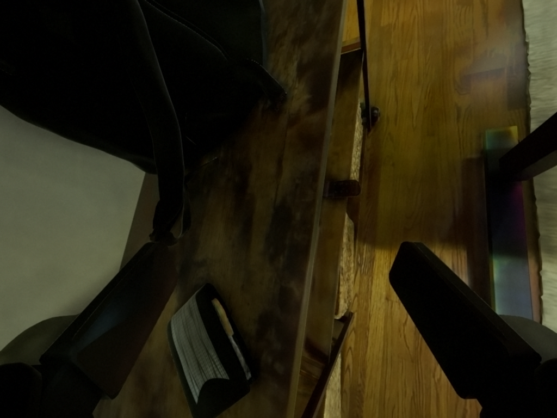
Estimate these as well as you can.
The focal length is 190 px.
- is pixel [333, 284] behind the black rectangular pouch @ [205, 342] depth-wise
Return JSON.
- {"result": true}
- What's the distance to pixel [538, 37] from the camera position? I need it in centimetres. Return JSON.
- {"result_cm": 73}
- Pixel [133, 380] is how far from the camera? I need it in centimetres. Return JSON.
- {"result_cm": 28}
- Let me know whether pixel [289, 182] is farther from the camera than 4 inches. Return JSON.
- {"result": true}
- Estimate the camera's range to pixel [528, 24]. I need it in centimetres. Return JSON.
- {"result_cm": 75}
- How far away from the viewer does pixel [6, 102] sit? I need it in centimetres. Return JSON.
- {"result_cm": 18}
